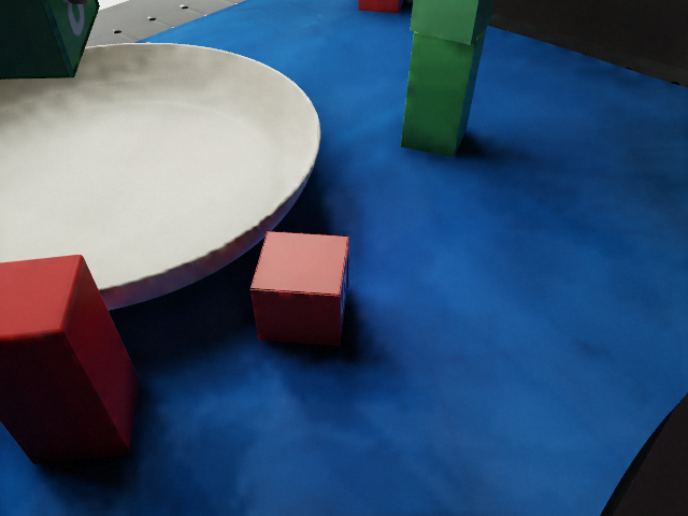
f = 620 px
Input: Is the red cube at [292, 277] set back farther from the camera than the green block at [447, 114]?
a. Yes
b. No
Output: b. No
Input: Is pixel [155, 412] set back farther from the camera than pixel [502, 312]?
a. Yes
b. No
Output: b. No
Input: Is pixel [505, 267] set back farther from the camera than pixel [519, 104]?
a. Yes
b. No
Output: b. No
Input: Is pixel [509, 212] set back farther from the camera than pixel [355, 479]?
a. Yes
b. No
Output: a. Yes
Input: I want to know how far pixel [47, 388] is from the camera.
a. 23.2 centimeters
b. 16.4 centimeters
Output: b. 16.4 centimeters
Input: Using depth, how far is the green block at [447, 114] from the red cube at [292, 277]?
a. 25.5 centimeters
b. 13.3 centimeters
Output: b. 13.3 centimeters
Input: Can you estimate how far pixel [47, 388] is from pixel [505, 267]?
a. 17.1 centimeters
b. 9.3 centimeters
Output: a. 17.1 centimeters
